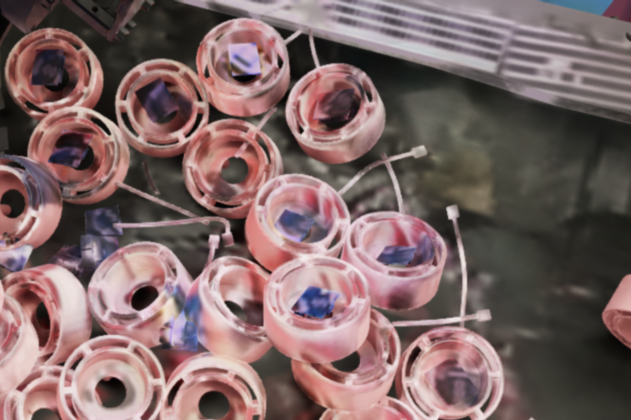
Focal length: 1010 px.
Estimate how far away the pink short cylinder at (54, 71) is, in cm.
60.4
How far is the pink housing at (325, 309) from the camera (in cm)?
51.9
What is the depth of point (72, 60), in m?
0.628
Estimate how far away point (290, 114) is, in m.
0.603
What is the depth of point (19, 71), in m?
0.614
